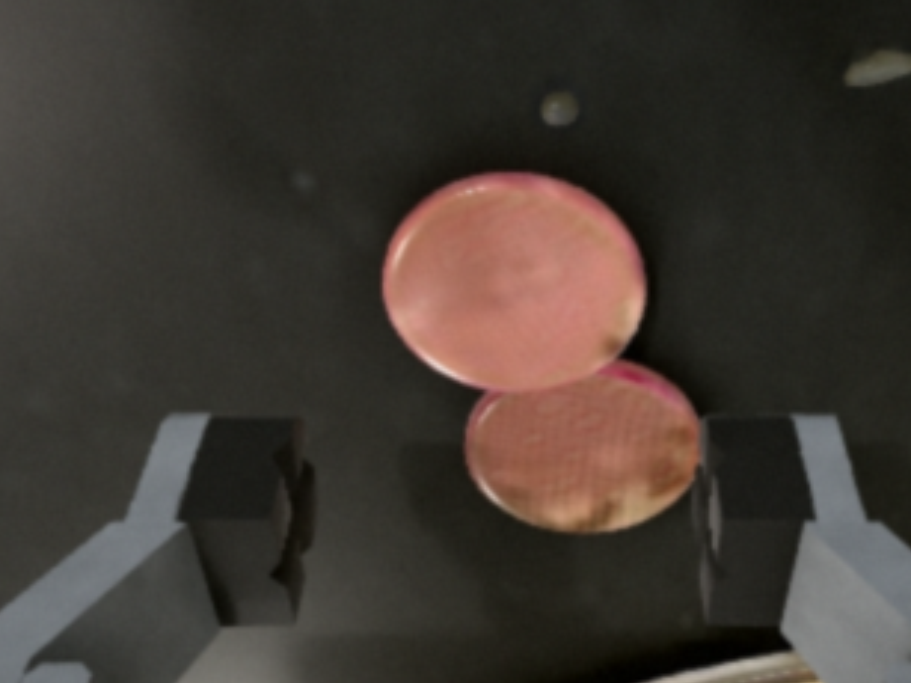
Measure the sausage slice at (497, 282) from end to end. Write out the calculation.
Actual size ≈ 3.3 cm
Endpoints: (382, 282), (643, 282)
Size in the image = 643 - 382 = 261 px
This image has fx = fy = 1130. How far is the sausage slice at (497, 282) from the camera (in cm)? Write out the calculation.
Depth = focal length * actual size / size in the image = 1130 * 3.3 / 261 = 14.3 cm
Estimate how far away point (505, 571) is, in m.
0.19
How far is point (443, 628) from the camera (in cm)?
19.8
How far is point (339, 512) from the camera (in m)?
0.18
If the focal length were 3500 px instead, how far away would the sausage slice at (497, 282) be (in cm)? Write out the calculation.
Depth = focal length * actual size / size in the image = 3500 * 3.3 / 261 = 44.3 cm
